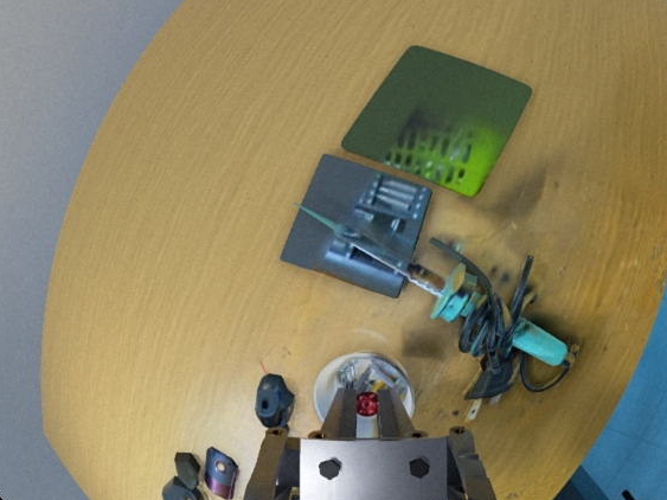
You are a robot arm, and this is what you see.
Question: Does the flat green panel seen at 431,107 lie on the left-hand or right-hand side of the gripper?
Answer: right

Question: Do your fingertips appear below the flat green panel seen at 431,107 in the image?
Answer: yes

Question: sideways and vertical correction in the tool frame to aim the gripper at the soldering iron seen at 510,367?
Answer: right: 10.0 cm, up: 1.4 cm

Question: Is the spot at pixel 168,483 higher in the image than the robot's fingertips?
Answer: no

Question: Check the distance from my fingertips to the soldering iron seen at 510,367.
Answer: about 10.2 cm

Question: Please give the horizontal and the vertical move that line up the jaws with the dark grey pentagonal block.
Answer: left: 18.9 cm, down: 12.6 cm

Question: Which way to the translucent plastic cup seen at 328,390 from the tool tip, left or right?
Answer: left

